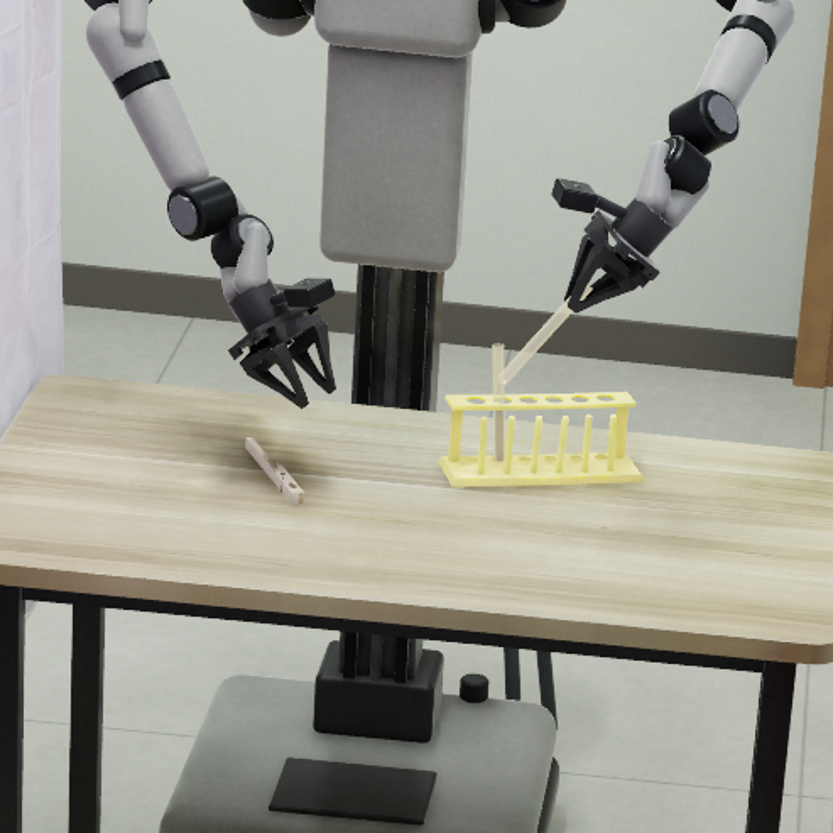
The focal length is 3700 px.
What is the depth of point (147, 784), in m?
5.193
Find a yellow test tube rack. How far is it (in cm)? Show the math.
Location: (605, 470)
Opposite edges: (449, 441), (626, 437)
Apparent span = √((626 - 449)² + (441 - 437)²) = 177 px
True span ≈ 21.7 cm
Distance from the camera = focal length · true span / apparent span = 3700 · 21.7 / 177 = 453.6 cm
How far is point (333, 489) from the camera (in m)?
4.302
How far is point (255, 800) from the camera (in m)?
4.758
